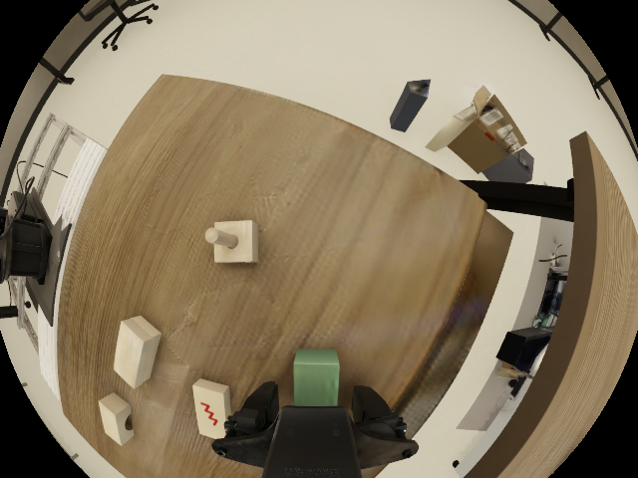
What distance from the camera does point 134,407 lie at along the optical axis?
0.487ft

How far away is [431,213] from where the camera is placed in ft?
0.577

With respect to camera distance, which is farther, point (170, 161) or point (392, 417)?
point (170, 161)

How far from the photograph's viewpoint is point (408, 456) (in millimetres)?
69

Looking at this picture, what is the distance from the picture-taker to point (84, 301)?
0.161m

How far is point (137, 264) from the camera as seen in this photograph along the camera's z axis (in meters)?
0.168

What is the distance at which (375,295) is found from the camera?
0.168 meters

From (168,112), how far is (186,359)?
253 millimetres

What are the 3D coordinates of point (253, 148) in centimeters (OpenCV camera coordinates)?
(-5.6, -7.7, 18.0)

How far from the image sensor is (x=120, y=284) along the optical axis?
16.5cm

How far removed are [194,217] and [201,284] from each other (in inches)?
2.21

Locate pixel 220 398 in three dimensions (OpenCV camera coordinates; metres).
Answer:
(-0.080, 0.130, 0.142)

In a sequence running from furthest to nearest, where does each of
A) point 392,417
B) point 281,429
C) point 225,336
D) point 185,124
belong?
1. point 185,124
2. point 225,336
3. point 392,417
4. point 281,429

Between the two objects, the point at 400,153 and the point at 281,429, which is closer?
the point at 281,429

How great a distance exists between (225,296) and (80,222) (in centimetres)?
23.2

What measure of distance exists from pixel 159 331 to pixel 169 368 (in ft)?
0.125

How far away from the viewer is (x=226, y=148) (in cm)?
18.0
